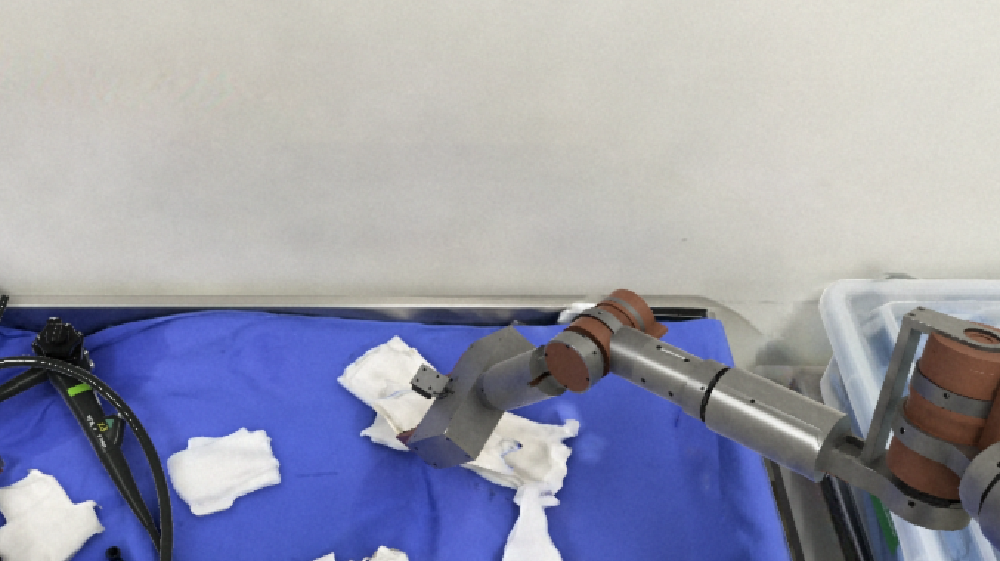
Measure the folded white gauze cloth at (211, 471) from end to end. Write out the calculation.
Actual size ≈ 11.6 cm
Endpoints: (172, 485), (271, 452)
Size in pixels = sqrt((271 - 172)^2 + (485 - 452)^2) = 104 px
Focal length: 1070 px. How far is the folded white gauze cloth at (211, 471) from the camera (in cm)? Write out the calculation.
Depth = focal length * actual size / size in pixels = 1070 * 11.6 / 104 = 119.3 cm
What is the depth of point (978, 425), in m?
0.731
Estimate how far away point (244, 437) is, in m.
1.245
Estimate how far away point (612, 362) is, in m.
0.947
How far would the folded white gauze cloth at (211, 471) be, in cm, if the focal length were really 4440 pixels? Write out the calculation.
Depth = focal length * actual size / size in pixels = 4440 * 11.6 / 104 = 495.2 cm
